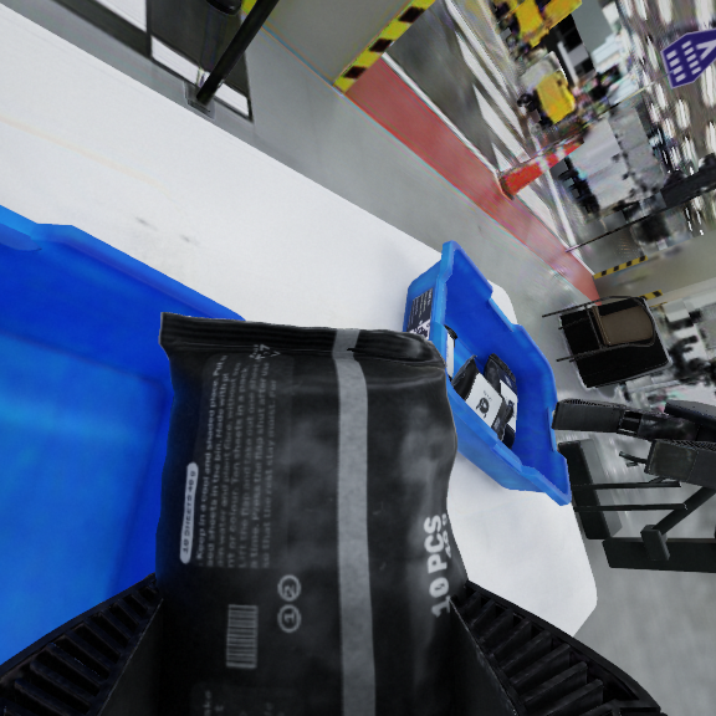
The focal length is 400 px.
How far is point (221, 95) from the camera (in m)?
1.606
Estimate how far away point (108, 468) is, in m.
0.232
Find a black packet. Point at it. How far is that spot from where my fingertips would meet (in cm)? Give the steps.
Where the fingertips would meet: at (305, 591), depth ≈ 11.4 cm
Black packet: at (361, 583), depth ≈ 8.6 cm
Forward = object depth - fingertip depth = 8.6 - 11.4 = -2.8 cm
Right of the fingertips ≈ 1.2 cm
Down from the fingertips ≈ -1.8 cm
Straight-line distance = sqrt(forward^2 + right^2 + down^2) = sqrt((-2.8)^2 + 1.2^2 + (-1.8)^2) = 3.5 cm
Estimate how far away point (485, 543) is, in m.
0.497
